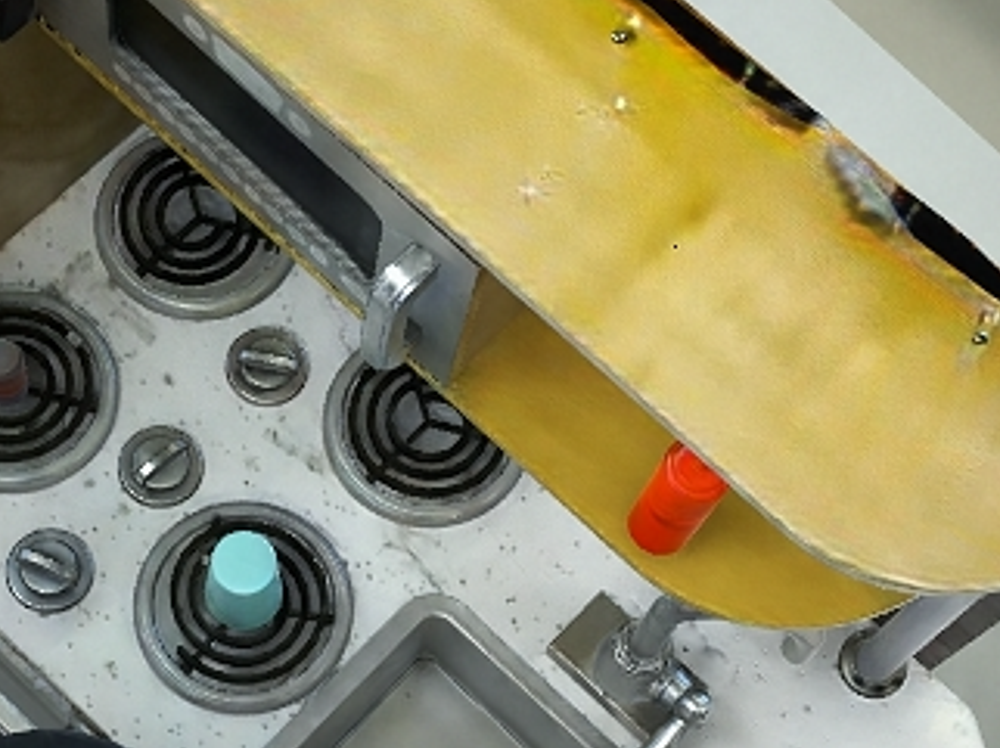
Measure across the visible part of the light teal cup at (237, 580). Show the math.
Real size ~ 4.5 cm
Endpoints: (205, 580), (281, 580)
Size in pixels = 281 - 205 = 76 px
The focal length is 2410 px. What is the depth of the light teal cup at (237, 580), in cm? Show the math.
Distance = focal length * real size / size in pixels = 2410 * 4.5 / 76 = 142.7 cm
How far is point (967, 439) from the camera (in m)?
1.123
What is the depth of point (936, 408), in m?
1.126
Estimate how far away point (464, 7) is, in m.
1.170
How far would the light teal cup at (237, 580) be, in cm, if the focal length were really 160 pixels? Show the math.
Distance = focal length * real size / size in pixels = 160 * 4.5 / 76 = 9.5 cm
